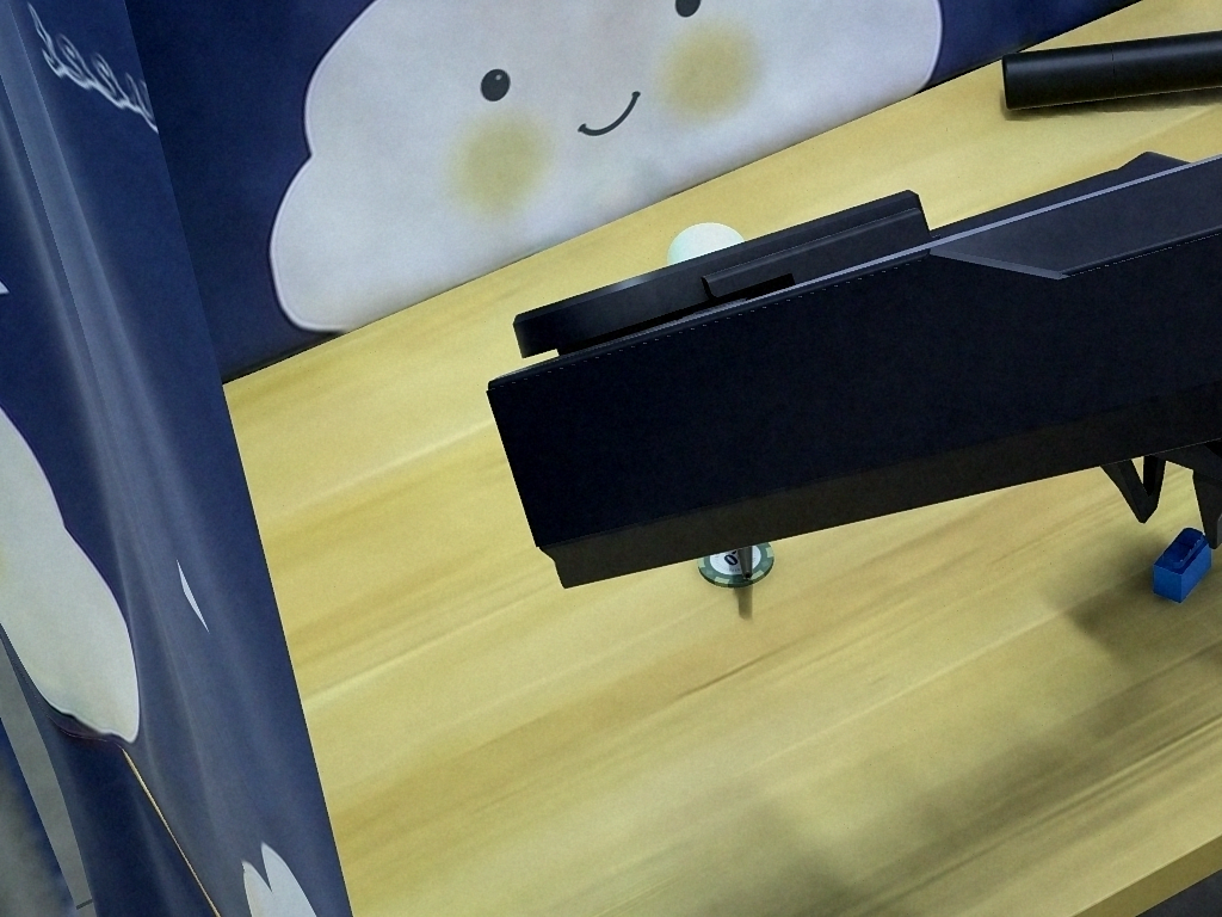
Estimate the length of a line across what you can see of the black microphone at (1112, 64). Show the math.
Physical span ≈ 3.4 cm
Opposite edges: (1110, 43), (1116, 97)
Span in pixels = √((1116 - 1110)² + (97 - 43)²) = 54 px
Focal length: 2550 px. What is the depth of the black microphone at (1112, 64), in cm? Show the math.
Distance = focal length · physical span / span in pixels = 2550 · 3.4 / 54 = 160.6 cm
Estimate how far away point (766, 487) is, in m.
0.881
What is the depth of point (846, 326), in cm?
84.7
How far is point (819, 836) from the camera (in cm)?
117.6
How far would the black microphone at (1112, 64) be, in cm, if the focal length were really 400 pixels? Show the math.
Distance = focal length · physical span / span in pixels = 400 · 3.4 / 54 = 25.2 cm
